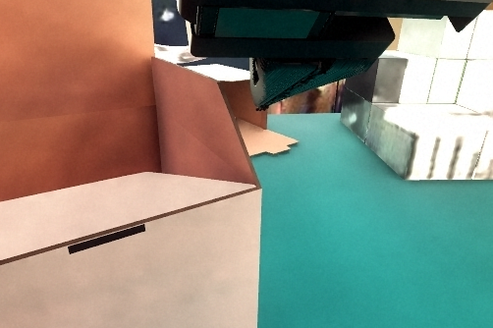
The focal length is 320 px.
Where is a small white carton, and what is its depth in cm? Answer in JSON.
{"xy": [443, 91], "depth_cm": 78.0}
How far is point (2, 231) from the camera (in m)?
0.098
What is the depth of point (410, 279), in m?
0.392
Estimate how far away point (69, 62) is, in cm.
20.5
